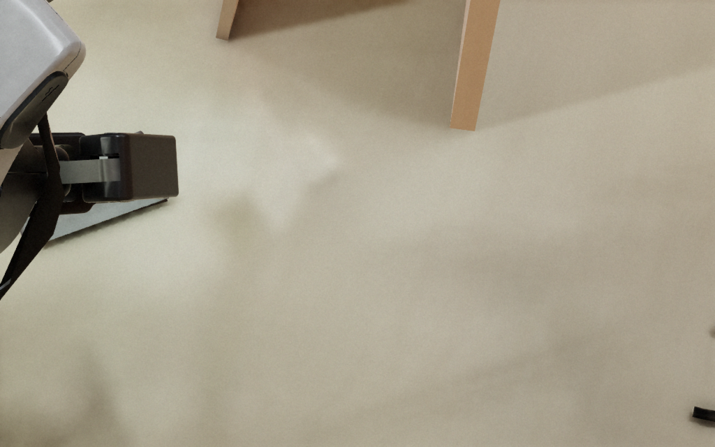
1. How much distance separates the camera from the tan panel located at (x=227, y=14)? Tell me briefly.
The depth is 32.9 inches.
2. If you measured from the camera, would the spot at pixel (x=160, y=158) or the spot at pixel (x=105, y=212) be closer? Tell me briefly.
Pretty sure it's the spot at pixel (x=160, y=158).
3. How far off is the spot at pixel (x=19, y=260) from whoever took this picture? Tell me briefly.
Looks like 18.9 inches.
